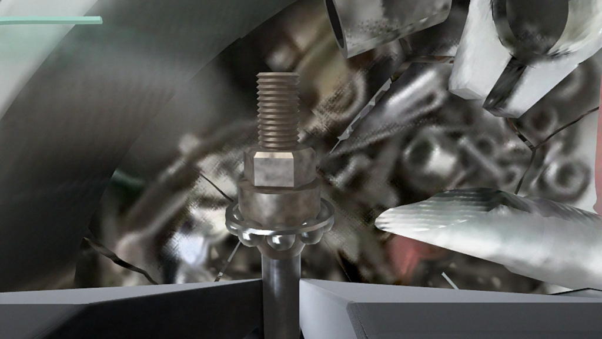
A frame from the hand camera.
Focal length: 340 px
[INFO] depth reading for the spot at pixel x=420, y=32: 11 cm
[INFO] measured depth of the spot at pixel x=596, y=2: 10 cm
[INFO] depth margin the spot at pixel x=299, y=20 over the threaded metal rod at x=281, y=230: 4 cm
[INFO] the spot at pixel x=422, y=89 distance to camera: 11 cm
